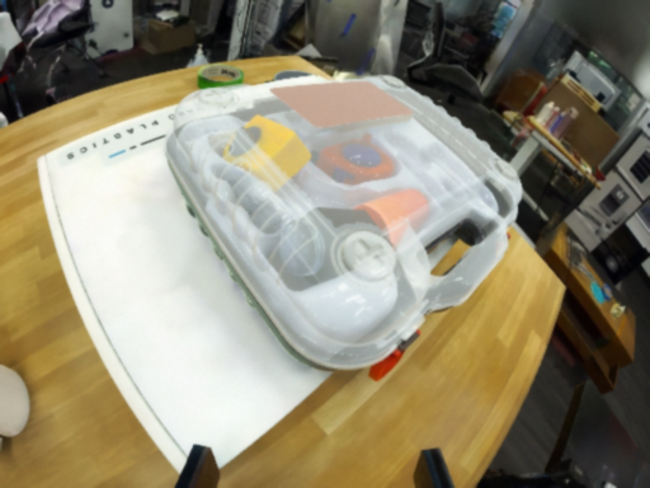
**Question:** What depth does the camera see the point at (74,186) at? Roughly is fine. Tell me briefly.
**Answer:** Depth: 21 cm.

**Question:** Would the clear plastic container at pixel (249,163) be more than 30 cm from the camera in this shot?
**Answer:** No

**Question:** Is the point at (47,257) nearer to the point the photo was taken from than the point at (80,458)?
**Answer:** No

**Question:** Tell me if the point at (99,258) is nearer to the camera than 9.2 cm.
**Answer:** No

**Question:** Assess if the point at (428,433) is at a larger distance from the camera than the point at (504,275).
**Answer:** No

